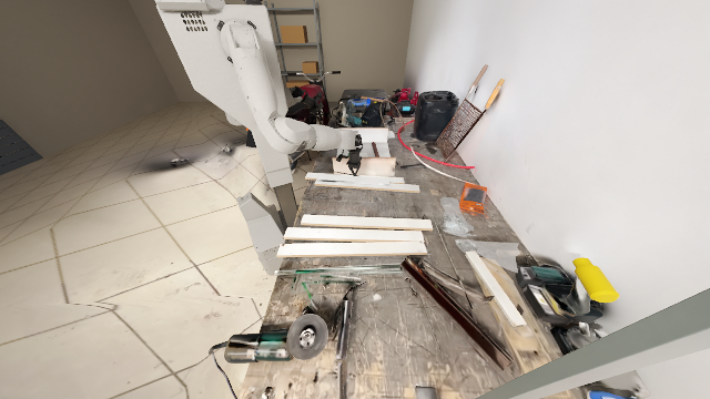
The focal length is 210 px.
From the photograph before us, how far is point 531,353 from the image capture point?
23.85 inches

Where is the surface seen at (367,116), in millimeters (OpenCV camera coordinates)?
(121, -787, 1960)

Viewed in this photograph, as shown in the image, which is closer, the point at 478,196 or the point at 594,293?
the point at 594,293

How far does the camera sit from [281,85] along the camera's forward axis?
1.048 meters

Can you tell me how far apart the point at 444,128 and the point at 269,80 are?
139.8 cm

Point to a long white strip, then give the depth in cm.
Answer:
(342,223), 102.4 cm

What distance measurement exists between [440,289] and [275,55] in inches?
48.49

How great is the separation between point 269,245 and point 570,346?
150.8 centimetres

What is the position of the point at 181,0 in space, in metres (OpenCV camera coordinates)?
(-0.612, -0.702, 0.725)

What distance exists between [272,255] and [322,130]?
107.1 centimetres

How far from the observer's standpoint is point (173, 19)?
0.767 metres

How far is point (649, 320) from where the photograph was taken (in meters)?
0.117

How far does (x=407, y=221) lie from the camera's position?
1.025 metres

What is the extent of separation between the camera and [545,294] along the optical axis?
2.307 ft

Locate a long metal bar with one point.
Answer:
[448,282]

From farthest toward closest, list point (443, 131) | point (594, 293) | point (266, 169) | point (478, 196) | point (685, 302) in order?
point (443, 131)
point (266, 169)
point (478, 196)
point (594, 293)
point (685, 302)

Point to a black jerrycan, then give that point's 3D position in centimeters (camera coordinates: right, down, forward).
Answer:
[428,119], at (58.2, -63.5, 162.5)

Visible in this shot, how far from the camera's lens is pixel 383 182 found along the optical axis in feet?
4.191

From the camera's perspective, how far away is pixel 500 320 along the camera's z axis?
0.674 meters

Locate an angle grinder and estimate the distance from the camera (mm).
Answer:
[283,344], 586 mm

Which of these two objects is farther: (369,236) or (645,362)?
(369,236)
